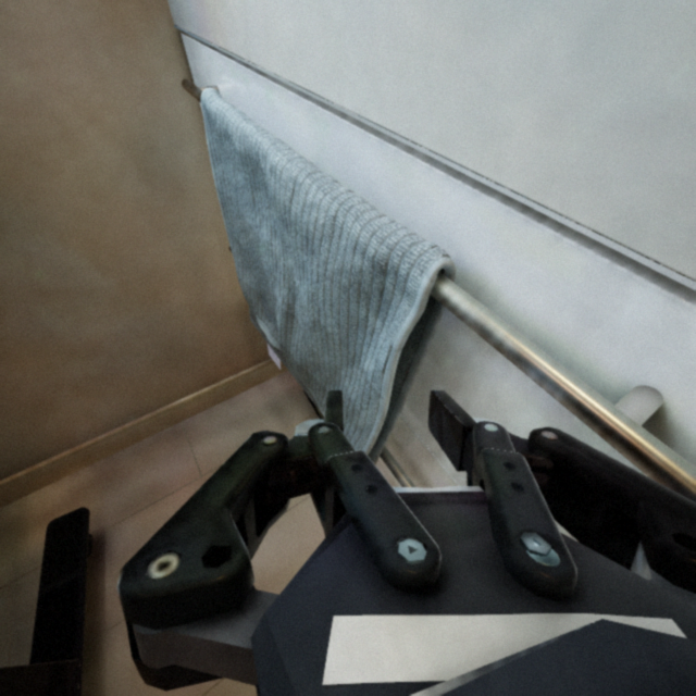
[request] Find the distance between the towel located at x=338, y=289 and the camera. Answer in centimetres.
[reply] Its depth is about 23.6 cm.
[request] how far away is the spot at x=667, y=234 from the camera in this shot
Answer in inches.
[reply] Looks like 4.1 in.
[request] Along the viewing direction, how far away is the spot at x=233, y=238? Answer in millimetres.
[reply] Roughly 470 mm from the viewpoint.
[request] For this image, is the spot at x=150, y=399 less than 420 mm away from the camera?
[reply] No.
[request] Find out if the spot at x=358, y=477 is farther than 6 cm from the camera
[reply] Yes.
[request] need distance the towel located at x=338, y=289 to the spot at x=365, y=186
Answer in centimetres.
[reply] It's about 7.6 cm.
